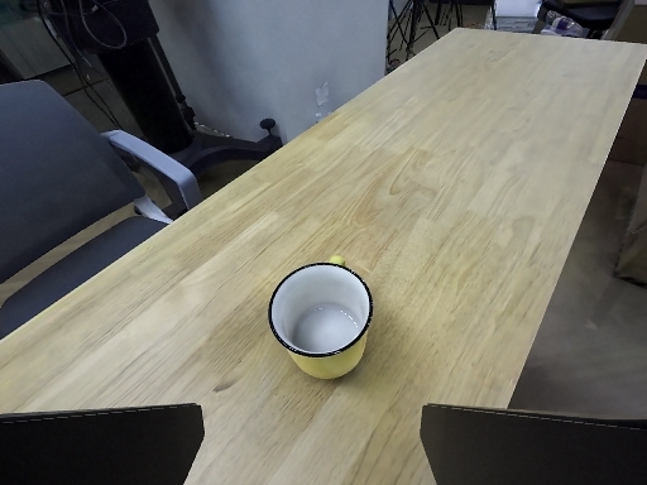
camera range to the yellow cup at (x=335, y=298): 34cm
camera range to pixel (x=153, y=466): 6cm
camera range to pixel (x=420, y=207): 46cm
camera range to pixel (x=152, y=75): 121cm
